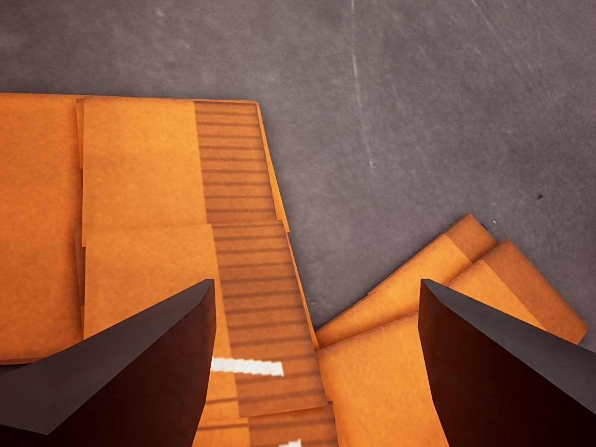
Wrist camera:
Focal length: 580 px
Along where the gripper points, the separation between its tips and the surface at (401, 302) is 15 centimeters.
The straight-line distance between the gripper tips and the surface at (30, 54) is 25 centimeters.
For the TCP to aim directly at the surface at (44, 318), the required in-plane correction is 10 centimeters to the left and 6 centimeters down.
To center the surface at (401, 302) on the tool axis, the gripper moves 4 centimeters to the right and 7 centimeters down.
